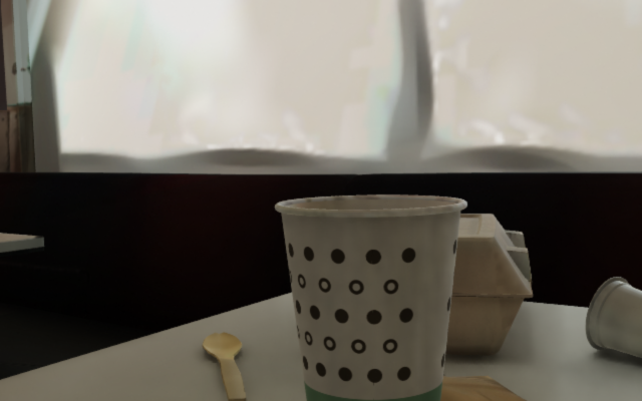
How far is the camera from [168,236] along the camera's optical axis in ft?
5.48

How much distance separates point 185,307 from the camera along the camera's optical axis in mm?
1625

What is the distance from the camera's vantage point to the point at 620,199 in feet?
3.69

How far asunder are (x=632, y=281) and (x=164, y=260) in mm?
973

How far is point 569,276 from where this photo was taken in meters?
1.16

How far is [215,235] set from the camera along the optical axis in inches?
62.45

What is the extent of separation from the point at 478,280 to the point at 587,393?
0.317 ft

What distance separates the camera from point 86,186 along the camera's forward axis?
184.7 centimetres

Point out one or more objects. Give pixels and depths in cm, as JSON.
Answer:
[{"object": "paper cup", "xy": [380, 350], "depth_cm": 32.4}, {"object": "spoon", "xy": [232, 384], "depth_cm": 44.2}]

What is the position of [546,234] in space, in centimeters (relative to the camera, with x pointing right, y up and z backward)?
(34.8, -5.2, -118.3)

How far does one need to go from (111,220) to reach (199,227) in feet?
0.93

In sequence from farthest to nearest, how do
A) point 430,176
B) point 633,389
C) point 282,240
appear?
point 282,240 → point 430,176 → point 633,389

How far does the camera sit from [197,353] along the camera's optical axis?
20.54 inches

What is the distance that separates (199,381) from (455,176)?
2.927 feet

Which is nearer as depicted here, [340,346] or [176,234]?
[340,346]

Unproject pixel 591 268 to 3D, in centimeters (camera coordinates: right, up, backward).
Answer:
(40.4, -10.1, -114.2)

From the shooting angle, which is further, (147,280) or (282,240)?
(147,280)

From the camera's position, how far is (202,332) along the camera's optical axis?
22.83 inches
